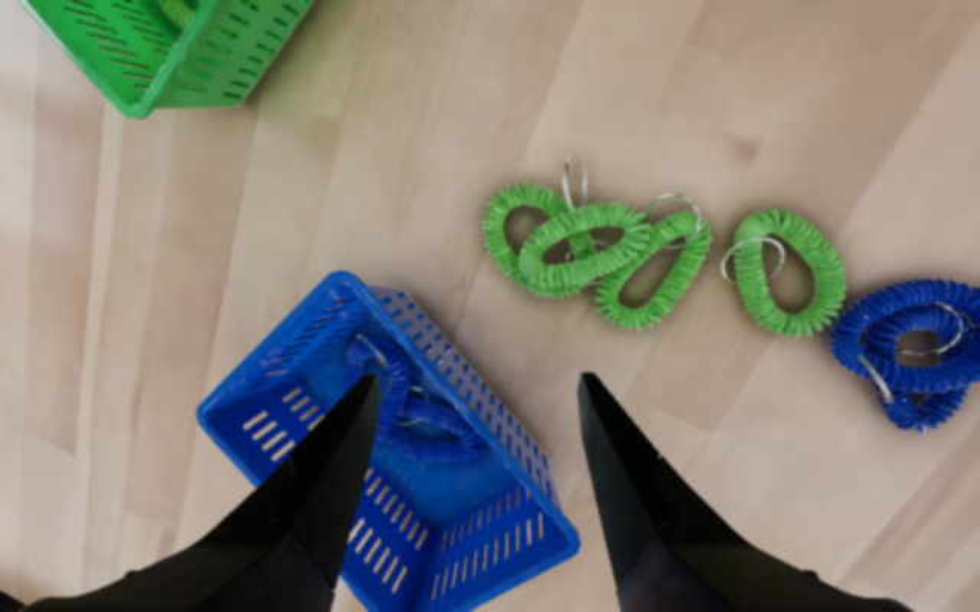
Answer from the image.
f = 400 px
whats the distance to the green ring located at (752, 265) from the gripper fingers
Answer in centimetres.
13.2 centimetres
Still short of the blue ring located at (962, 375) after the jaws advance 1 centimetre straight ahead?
yes
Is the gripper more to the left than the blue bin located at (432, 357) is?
no
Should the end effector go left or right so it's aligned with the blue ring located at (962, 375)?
right
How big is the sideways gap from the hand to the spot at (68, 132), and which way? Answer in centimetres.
left: 24.8 centimetres
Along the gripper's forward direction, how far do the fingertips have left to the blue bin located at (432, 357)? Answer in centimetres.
4.0 centimetres
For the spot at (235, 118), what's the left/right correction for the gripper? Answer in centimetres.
left: 13.4 centimetres
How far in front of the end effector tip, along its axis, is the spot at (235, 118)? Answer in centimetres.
14.7 centimetres
